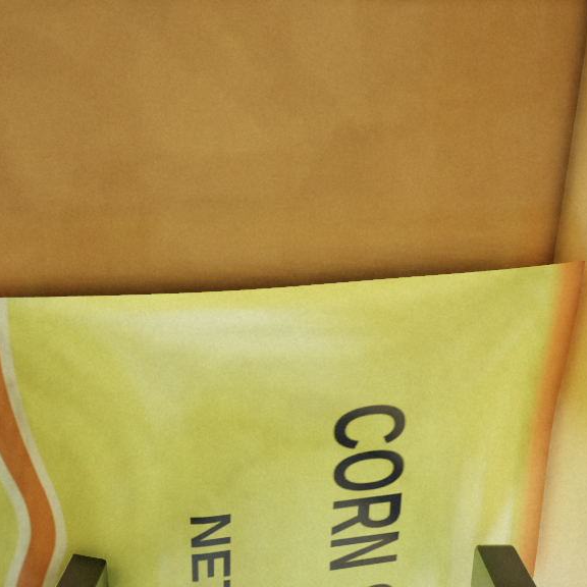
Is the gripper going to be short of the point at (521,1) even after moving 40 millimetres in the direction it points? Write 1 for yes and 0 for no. 0
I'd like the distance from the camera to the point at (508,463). 121 millimetres
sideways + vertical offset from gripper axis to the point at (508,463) right by 47 millimetres, up by 16 millimetres
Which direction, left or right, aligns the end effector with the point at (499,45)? right
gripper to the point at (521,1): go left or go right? right
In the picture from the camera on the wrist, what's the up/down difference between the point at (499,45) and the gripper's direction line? up by 102 millimetres
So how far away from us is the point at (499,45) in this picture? 105 millimetres
